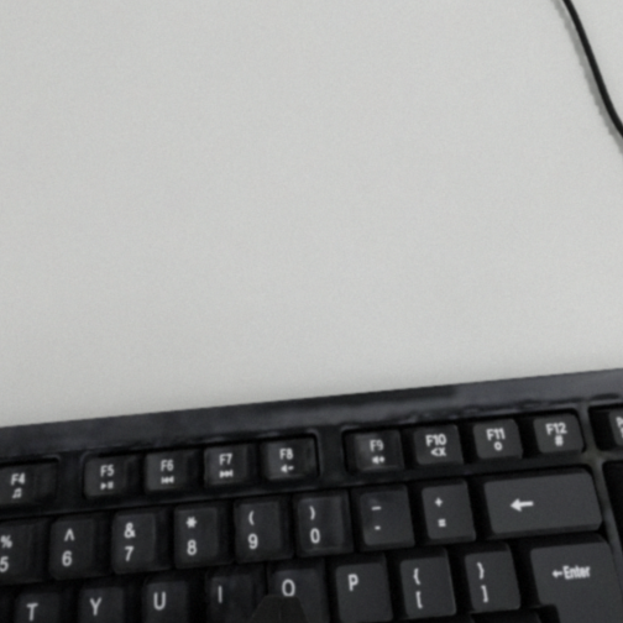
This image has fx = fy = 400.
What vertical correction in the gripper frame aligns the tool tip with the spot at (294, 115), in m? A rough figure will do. Up by 0.16m.
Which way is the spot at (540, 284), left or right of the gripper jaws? Right.
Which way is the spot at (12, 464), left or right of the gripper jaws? Left.
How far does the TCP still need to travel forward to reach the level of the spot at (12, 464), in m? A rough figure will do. 0.04m.
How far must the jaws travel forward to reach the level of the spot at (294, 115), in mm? 118mm.
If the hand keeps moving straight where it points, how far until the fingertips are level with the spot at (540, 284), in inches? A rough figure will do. 3in.
